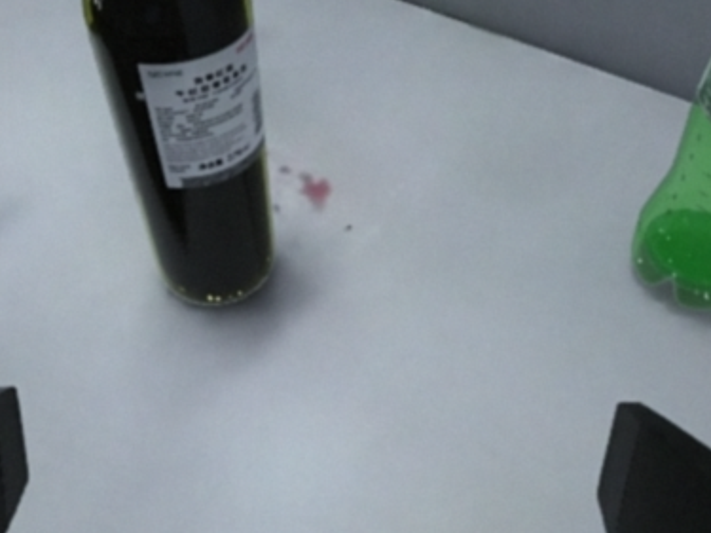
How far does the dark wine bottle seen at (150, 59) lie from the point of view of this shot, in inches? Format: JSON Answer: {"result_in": 9.1}
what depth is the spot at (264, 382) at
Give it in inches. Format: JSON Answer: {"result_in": 12.3}
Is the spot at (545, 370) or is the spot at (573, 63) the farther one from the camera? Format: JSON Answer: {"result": "spot at (573, 63)"}
